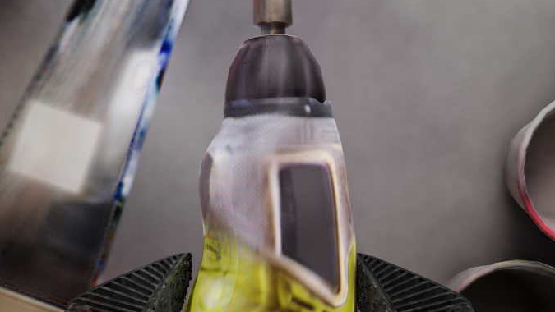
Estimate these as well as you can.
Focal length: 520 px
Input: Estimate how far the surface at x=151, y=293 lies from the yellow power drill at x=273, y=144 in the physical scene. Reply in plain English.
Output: Roughly 61 mm.
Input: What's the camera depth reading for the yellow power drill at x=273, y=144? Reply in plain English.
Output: 169 mm.
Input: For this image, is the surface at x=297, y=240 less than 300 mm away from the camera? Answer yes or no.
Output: yes
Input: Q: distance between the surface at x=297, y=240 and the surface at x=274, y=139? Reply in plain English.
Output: Straight line: 33 mm.
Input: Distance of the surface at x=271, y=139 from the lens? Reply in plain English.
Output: Around 169 mm.
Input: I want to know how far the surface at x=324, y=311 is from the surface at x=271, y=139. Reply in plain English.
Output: I'd say 59 mm.
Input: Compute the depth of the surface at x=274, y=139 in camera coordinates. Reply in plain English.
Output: It's 169 mm away.
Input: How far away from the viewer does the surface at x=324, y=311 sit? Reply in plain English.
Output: Approximately 172 mm.
